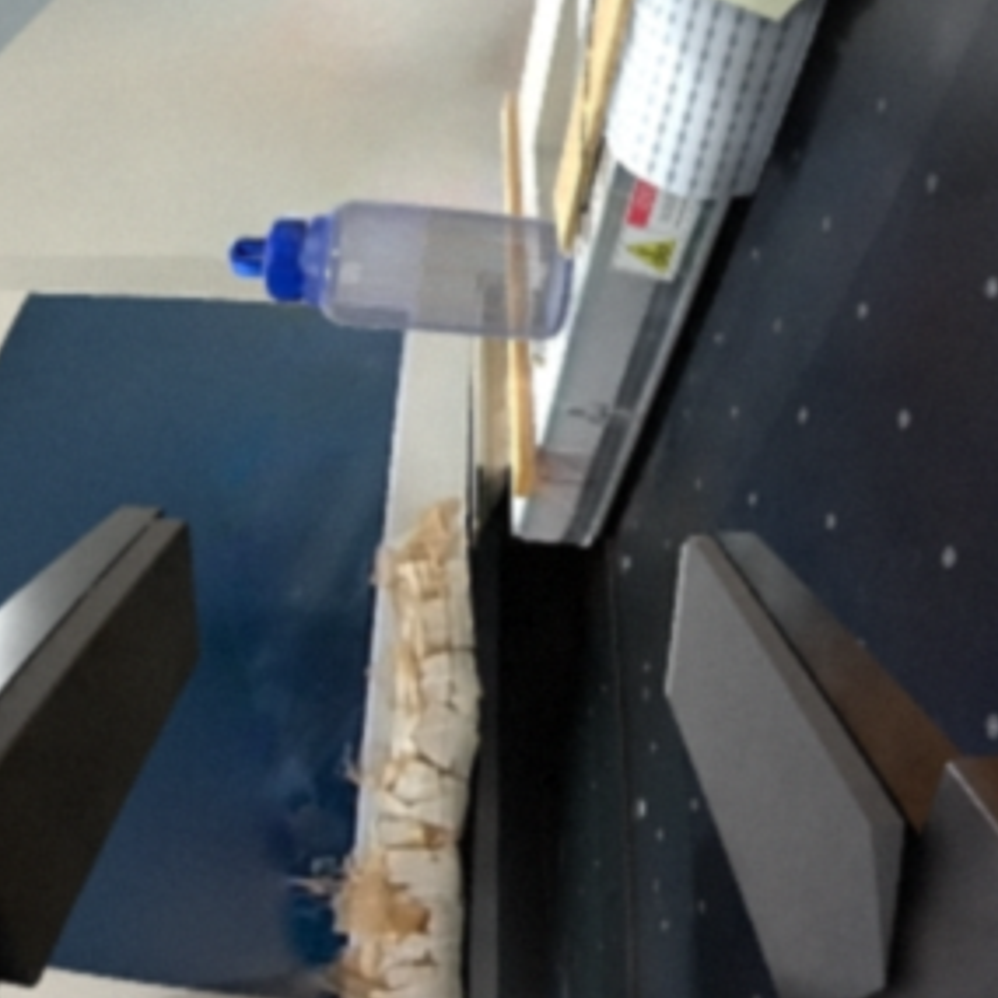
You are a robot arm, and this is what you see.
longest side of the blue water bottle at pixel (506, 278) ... 203 millimeters.
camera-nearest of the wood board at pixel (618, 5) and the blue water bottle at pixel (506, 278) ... The wood board.
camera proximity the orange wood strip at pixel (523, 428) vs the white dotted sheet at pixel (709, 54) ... The white dotted sheet.
